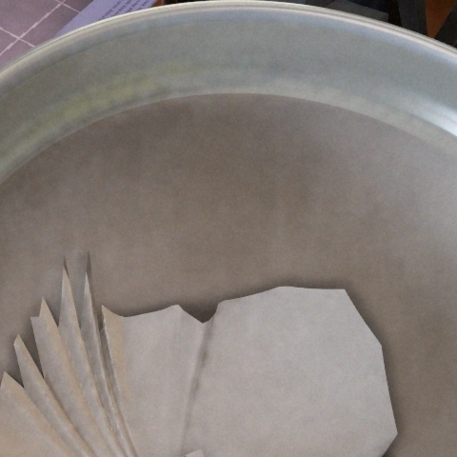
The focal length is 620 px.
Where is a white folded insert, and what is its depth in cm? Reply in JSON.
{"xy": [258, 364], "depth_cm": 20.8}
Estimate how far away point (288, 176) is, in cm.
15.0
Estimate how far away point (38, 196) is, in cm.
11.8
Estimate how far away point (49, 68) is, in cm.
9.6
